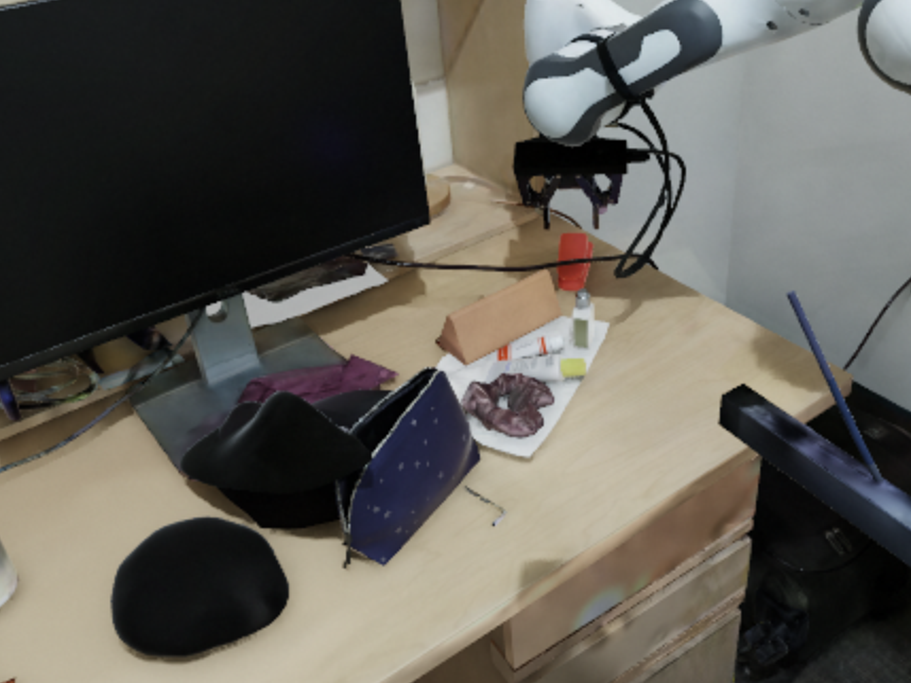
What is the true length of the brown case at (540, 302), not its size in pixels in millimeters? 168mm
Do you know how wide the purple scrunchie is in millimeters? 90mm
How wide is the brown case at (540, 302), so I know how far to open the claw in millimeters? 70mm
Could you estimate how far the purple scrunchie is from the camera in millimeters? 993mm
Range to the black computer monitor at (175, 88) in millimeters? 879mm
Given the dark blue zip pouch at (408, 450) and the brown case at (540, 302), return the one closer to the camera. the dark blue zip pouch
